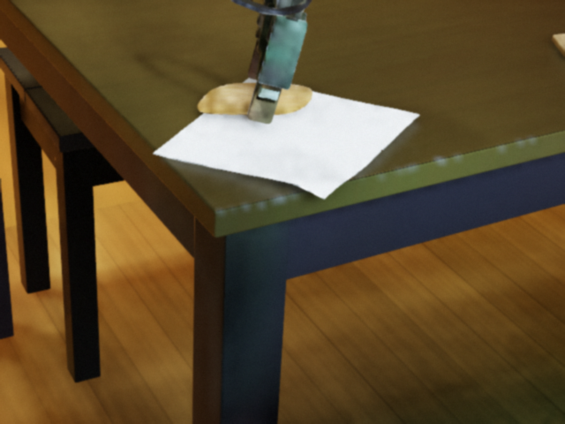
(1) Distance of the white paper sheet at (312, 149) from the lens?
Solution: I'd say 0.9 metres.
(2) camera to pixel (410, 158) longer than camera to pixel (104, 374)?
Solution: nope
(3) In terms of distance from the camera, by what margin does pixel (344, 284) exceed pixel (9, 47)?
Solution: Close to 0.8 metres.
